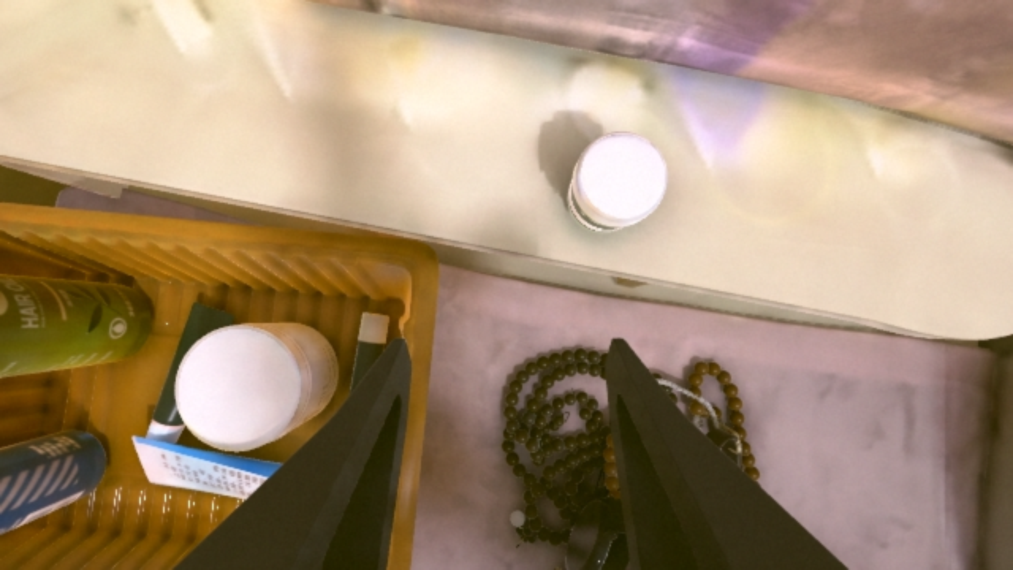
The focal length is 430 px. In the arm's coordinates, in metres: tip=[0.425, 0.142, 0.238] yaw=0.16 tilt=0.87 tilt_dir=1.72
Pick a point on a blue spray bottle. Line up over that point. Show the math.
Blue spray bottle: at (49, 458)
Going straight down, the gripper lands at: (505, 333)
Offset right in the picture ~ -0.241 m
Offset up in the picture ~ -0.063 m
Picture right, in the arm's axes = (cos(yaw), sin(yaw)) = (cos(0.16), sin(0.16)) = (0.987, 0.159)
Picture up, in the arm's axes = (-sin(yaw), cos(yaw)) = (-0.159, 0.987)
Move = offset right * picture right + offset up * picture up = -0.241 * (0.987, 0.159) + (-0.063) * (-0.159, 0.987) = (-0.228, -0.101) m
Goal = tip + move = (0.425, 0.142) + (-0.228, -0.101) = (0.197, 0.041) m
Length of the move = sqrt((-0.228)**2 + (-0.101)**2) = 0.249 m
Lined up before the move (within 0.02 m)? 0.249 >= 0.02, so no
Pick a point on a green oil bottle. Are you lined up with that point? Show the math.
Green oil bottle: at (86, 325)
Going straight down, the gripper lands at: (505, 333)
Offset right in the picture ~ -0.214 m
Offset up in the picture ~ 0.006 m
Picture right, in the arm's axes = (cos(yaw), sin(yaw)) = (cos(0.16), sin(0.16)) = (0.987, 0.159)
Picture up, in the arm's axes = (-sin(yaw), cos(yaw)) = (-0.159, 0.987)
Move = offset right * picture right + offset up * picture up = -0.214 * (0.987, 0.159) + 0.006 * (-0.159, 0.987) = (-0.212, -0.028) m
Goal = tip + move = (0.425, 0.142) + (-0.212, -0.028) = (0.213, 0.114) m
Length of the move = sqrt((-0.212)**2 + (-0.028)**2) = 0.214 m
Lined up (within 0.02 m)? 0.214 >= 0.02, so no
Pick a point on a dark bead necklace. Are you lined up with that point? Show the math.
Dark bead necklace: at (513, 431)
Going straight down, the gripper lands at: (505, 333)
Offset right in the picture ~ 0.004 m
Offset up in the picture ~ -0.056 m
Picture right, in the arm's axes = (cos(yaw), sin(yaw)) = (cos(0.16), sin(0.16)) = (0.987, 0.159)
Picture up, in the arm's axes = (-sin(yaw), cos(yaw)) = (-0.159, 0.987)
Move = offset right * picture right + offset up * picture up = 0.004 * (0.987, 0.159) + (-0.056) * (-0.159, 0.987) = (0.013, -0.055) m
Goal = tip + move = (0.425, 0.142) + (0.013, -0.055) = (0.438, 0.087) m
Length of the move = sqrt(0.013**2 + (-0.055)**2) = 0.057 m
Lined up (within 0.02 m)? 0.057 >= 0.02, so no
